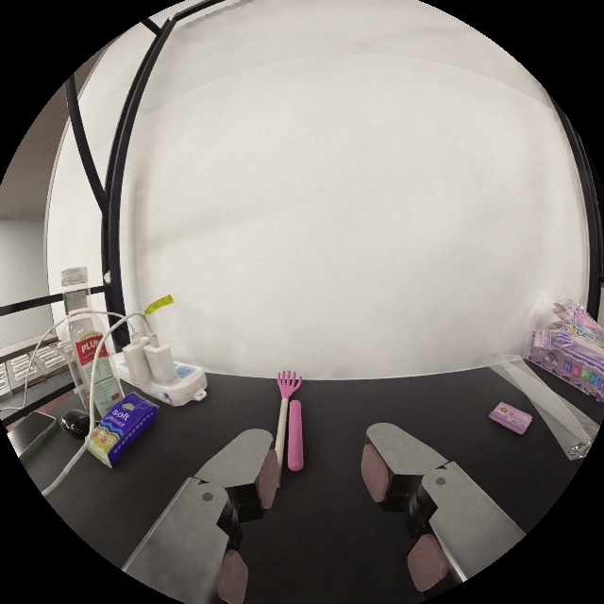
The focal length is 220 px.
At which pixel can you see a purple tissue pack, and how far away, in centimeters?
(126, 415), 18.1 centimeters

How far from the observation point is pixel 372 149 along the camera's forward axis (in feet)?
0.952

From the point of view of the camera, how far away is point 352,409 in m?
0.252

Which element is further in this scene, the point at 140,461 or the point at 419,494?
the point at 140,461

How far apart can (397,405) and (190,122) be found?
647mm

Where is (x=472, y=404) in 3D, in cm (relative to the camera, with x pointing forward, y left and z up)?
(20.9, -22.2, -13.3)

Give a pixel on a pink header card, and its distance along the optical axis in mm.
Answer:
[508, 416], 158 mm

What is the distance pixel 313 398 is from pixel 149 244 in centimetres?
44.4

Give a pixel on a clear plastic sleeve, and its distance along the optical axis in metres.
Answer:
(532, 383), 0.192 metres

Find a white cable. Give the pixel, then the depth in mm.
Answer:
(153, 306), 241 mm

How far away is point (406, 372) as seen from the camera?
342 mm

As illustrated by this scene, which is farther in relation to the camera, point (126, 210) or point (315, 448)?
point (126, 210)

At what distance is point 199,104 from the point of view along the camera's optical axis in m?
0.320

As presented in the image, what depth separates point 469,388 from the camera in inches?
9.64

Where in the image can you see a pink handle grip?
(293, 439)

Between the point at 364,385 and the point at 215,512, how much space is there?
11.26 inches

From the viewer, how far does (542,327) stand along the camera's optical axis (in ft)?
0.889

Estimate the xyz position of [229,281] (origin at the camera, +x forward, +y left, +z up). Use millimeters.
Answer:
(371, 125, 35)

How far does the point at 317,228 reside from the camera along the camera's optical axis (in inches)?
13.00

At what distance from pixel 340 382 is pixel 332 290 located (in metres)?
0.143

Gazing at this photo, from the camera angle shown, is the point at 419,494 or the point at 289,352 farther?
the point at 289,352

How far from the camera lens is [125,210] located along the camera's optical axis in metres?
0.397
